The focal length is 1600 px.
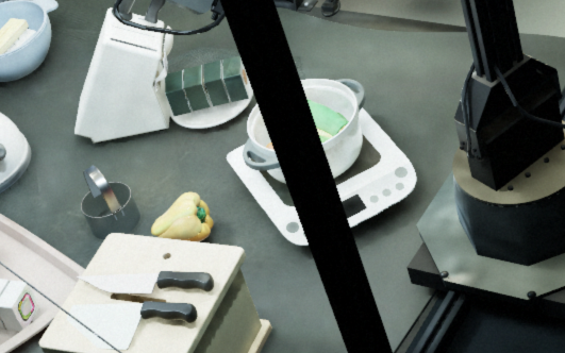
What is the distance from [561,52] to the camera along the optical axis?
1.760m

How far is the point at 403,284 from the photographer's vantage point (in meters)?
1.555

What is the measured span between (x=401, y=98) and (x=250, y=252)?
265 mm

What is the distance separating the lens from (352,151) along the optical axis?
5.366 ft

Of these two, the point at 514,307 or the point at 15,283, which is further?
the point at 15,283

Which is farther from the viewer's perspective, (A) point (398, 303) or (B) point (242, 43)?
(A) point (398, 303)

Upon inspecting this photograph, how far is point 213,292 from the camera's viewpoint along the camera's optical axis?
4.759ft

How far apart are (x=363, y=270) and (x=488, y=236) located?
50.5 centimetres

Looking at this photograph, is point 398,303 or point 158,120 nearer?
point 398,303

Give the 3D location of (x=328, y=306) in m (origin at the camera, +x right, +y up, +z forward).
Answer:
(0.045, -0.127, 1.559)

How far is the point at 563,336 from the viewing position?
1.456 metres

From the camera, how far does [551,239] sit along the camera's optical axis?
4.784ft

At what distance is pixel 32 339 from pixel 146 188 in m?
0.229

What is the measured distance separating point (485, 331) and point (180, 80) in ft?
1.710

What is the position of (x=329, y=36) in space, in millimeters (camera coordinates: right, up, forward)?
(55, 165, 1894)

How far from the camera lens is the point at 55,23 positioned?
206.6cm

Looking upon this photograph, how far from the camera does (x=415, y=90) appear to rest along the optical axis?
69.92 inches
